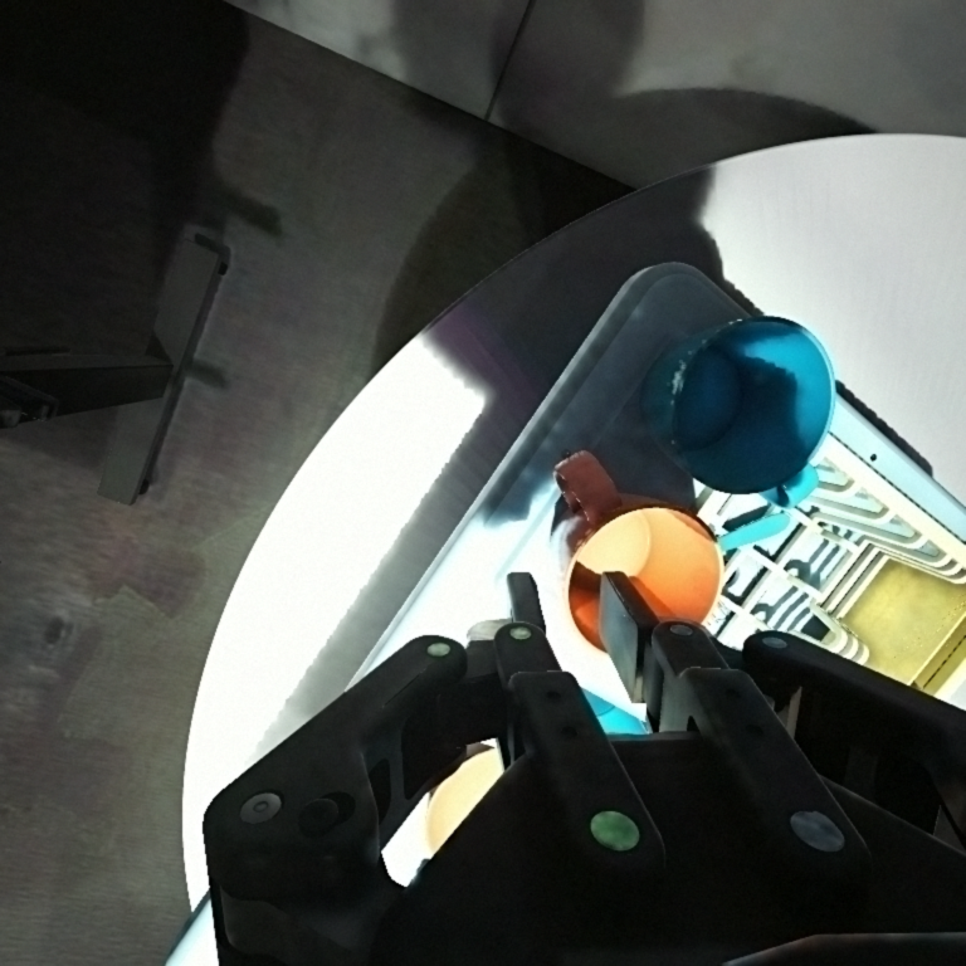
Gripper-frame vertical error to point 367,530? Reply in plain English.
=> The gripper's vertical error to point 367,530, expressed in its own frame, is 24 mm down.
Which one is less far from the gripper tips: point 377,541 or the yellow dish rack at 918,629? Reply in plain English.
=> I'd say point 377,541.
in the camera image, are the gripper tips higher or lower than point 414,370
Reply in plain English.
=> In the camera image, the gripper tips appear lower than point 414,370.
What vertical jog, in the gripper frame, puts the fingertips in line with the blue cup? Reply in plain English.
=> Roughly 49 mm up.
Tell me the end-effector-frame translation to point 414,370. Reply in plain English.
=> Shift 56 mm left, 66 mm up and 152 mm forward.
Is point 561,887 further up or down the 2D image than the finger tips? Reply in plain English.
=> In the 2D image, point 561,887 appears further down.
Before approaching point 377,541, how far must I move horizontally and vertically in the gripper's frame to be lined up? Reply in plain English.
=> To center point 377,541 on the tool axis, the gripper moves 80 mm left and 32 mm down.
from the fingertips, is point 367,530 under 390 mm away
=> Yes
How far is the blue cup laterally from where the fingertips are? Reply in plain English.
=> 73 mm right, more or less.
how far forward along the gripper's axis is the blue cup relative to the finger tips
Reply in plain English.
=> Roughly 60 mm ahead of the tips.
